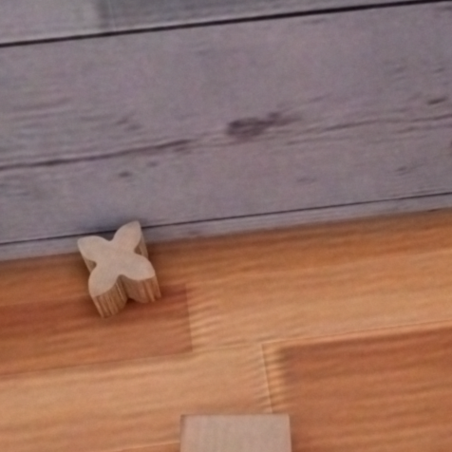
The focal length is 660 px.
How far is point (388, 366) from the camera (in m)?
0.243
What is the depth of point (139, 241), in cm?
24.3
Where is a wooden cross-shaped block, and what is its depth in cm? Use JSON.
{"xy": [119, 267], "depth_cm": 23.8}
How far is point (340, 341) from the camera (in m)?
0.248
